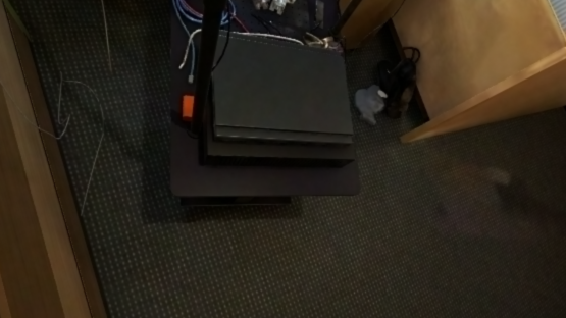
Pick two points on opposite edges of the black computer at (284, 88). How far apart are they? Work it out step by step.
True span ≈ 39.5 cm
Edge pixels: (212, 85), (347, 91)
Span in pixels = √((347 − 212)² + (91 − 85)²) = 135 px
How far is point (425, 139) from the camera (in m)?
2.133
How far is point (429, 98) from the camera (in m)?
1.803
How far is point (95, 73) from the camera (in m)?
1.450
